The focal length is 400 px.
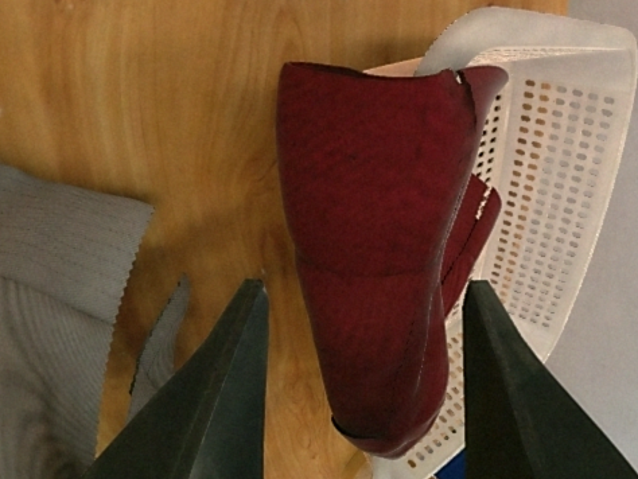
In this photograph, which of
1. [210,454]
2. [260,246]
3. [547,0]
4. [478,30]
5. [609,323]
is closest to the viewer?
[210,454]

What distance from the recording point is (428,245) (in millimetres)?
106

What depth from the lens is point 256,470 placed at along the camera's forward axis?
103mm

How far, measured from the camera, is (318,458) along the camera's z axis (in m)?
0.40

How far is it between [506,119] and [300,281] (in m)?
0.27

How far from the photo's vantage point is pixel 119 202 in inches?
6.20

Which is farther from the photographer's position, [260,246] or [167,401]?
[260,246]

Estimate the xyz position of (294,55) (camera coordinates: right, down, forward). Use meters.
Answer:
(-0.014, -0.091, 0.188)

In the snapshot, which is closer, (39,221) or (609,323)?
(39,221)

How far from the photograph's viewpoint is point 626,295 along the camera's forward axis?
0.37m

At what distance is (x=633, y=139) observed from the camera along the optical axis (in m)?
0.31

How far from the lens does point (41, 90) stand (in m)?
0.13

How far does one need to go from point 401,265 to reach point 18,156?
15.9 centimetres

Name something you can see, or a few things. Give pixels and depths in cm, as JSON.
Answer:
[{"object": "white plastic basket", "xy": [564, 38], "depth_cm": 13.2}, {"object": "dark red hat", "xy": [382, 179], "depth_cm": 8.8}]

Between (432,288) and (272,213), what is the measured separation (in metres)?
0.13

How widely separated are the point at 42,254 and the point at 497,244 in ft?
1.21

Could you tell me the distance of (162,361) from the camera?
6.80 inches

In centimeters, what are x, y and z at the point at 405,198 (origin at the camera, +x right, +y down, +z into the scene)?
(2.0, -0.9, 9.2)
